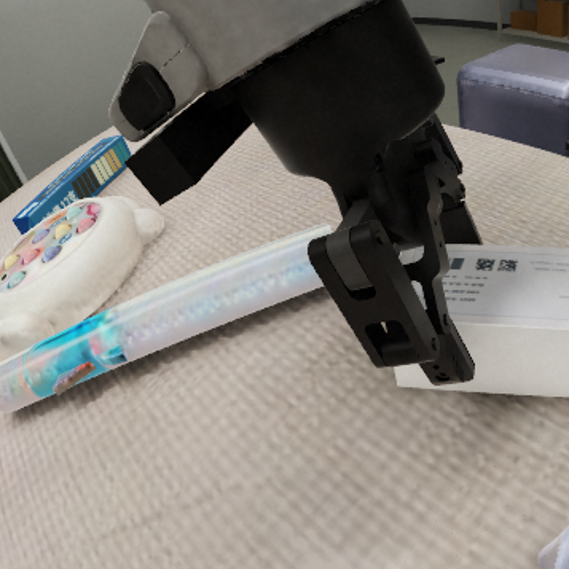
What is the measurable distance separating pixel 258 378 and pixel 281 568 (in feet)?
0.40

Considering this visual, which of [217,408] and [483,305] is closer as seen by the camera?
[483,305]

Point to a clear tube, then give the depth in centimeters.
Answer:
(153,317), 30.7 centimeters

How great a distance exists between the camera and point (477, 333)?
199 millimetres

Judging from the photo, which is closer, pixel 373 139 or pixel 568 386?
pixel 373 139

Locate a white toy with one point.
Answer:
(75, 265)

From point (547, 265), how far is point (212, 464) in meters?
0.22

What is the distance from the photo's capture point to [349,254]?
5.60 inches

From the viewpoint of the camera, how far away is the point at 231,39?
0.422 feet

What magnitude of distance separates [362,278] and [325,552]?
0.14 m

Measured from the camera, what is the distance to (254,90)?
14.9cm

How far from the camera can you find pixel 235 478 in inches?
9.35

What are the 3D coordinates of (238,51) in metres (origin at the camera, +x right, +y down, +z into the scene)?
(-0.017, -0.073, 0.131)

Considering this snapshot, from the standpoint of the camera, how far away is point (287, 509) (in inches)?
8.47

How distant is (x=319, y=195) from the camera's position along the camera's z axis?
0.43 m

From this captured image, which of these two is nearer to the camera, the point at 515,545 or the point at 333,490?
the point at 515,545

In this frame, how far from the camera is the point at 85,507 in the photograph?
250mm

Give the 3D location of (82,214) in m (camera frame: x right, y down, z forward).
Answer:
(-0.223, -0.079, 0.465)

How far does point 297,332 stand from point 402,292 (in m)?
0.17
